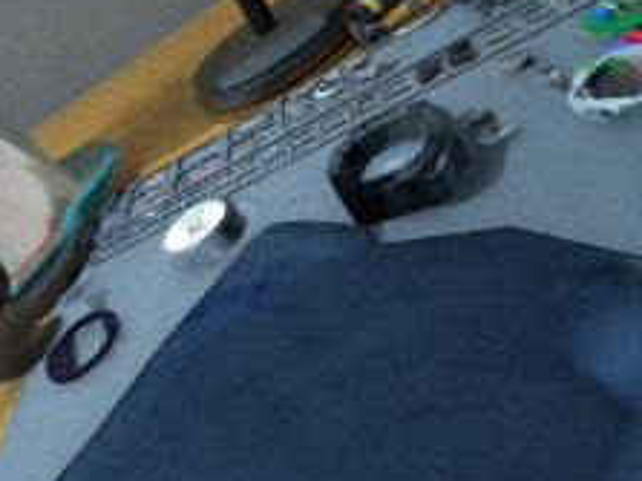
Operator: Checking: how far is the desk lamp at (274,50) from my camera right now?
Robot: 30.6 cm, roughly.
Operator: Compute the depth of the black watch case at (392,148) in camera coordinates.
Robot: Approximately 21.7 cm.
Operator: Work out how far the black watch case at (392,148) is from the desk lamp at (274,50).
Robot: The distance is about 11.9 cm.
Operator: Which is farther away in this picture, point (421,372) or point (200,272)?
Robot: Point (200,272) is deeper.
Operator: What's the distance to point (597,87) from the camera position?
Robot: About 19.8 cm from the camera.
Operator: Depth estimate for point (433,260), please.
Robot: 16.8 cm from the camera.
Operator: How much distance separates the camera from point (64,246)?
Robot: It's about 27.1 cm away.
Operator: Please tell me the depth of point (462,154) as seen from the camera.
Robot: Somewhere near 19.3 cm.
